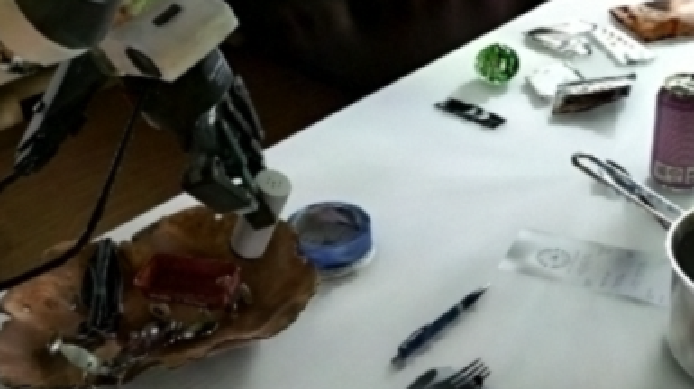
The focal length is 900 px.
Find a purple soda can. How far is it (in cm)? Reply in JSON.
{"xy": [675, 116], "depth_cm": 98.1}
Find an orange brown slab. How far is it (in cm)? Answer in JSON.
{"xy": [660, 18], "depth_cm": 139.6}
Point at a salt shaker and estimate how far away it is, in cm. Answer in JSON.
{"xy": [251, 242], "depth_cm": 76.8}
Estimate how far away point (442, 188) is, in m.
1.08
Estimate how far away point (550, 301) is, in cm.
88.4
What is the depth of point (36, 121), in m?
0.64
